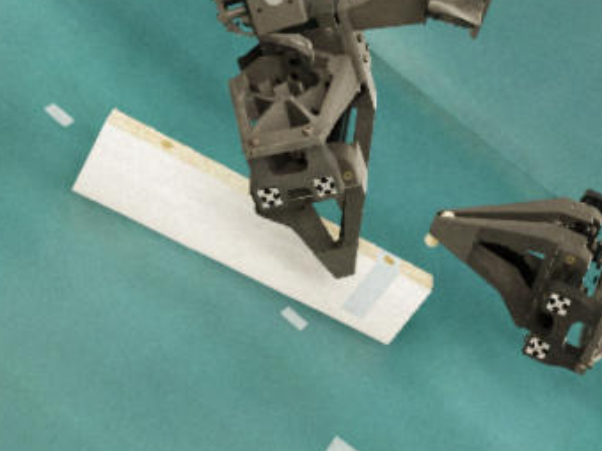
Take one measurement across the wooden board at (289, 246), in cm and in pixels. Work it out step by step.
Physical size ≈ 22.0 cm
Endpoints: (92, 148), (415, 310)
Apparent size = √((415 − 92)² + (310 − 148)²) = 361 px
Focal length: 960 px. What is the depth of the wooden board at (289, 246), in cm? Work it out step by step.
Depth = focal length × physical size ÷ apparent size = 960 × 22.0 ÷ 361 = 58.5 cm
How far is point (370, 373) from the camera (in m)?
0.61
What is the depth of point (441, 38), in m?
0.94
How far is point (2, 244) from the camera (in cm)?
51.1
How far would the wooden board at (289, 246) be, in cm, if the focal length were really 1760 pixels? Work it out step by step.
Depth = focal length × physical size ÷ apparent size = 1760 × 22.0 ÷ 361 = 107.3 cm
